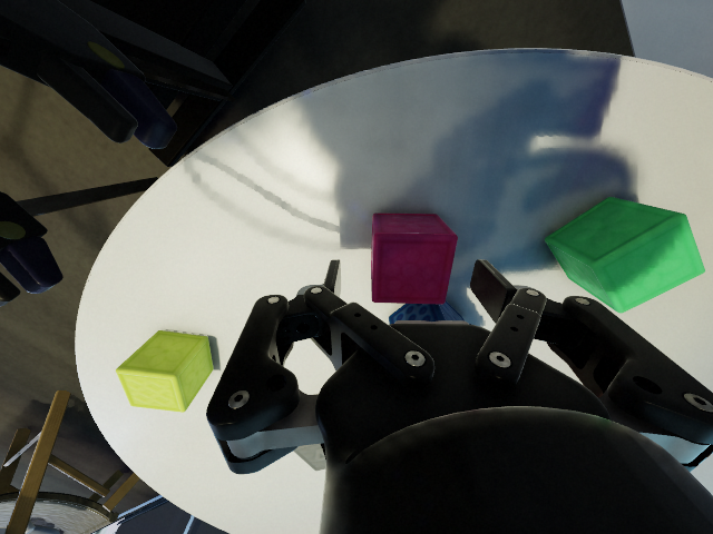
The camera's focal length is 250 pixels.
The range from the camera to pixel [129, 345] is 28.3 cm.
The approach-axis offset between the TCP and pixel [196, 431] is 5.4 cm.
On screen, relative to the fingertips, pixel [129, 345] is lower.
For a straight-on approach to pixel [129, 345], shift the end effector 29.4 cm left and 13.2 cm down.
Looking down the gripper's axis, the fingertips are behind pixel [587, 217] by 3.8 cm.
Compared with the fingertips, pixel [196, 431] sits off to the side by 26.7 cm left.
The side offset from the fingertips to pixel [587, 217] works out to 14.8 cm right.
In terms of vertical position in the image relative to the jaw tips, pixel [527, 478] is further down.
